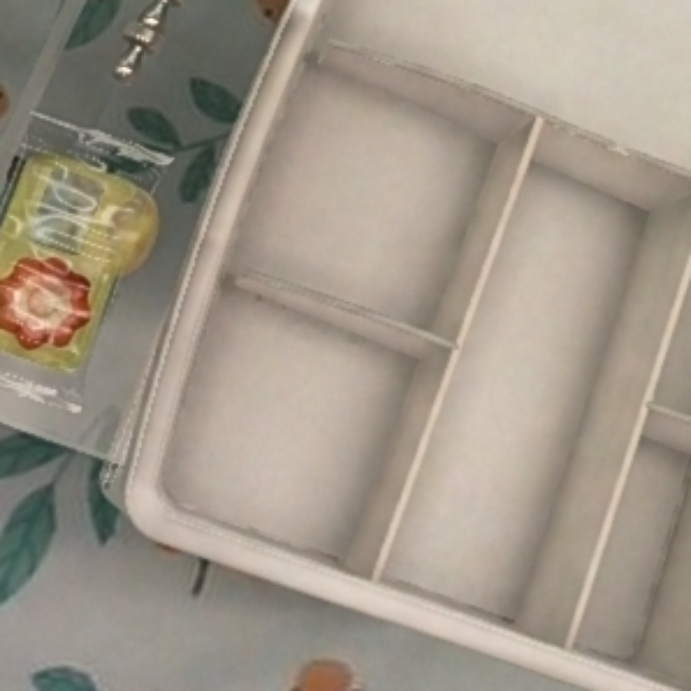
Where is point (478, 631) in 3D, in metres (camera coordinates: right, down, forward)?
(0.029, 0.061, 0.296)

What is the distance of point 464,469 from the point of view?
0.338 meters

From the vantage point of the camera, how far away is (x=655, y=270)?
333mm

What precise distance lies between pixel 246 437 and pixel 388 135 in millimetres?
82

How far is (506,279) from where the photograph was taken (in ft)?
1.130

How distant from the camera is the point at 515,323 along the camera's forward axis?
1.128 ft

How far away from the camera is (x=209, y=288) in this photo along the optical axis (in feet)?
1.005

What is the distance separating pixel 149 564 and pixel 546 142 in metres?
0.251

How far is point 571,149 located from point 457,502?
0.091m

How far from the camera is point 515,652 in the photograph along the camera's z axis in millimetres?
295

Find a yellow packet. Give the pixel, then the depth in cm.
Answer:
(42,272), 35.8 cm

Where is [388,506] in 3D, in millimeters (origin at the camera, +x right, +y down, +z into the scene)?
(10, 36, 310)

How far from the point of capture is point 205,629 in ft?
1.681

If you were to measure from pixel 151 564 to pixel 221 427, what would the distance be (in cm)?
19.7

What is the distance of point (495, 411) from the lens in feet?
1.118
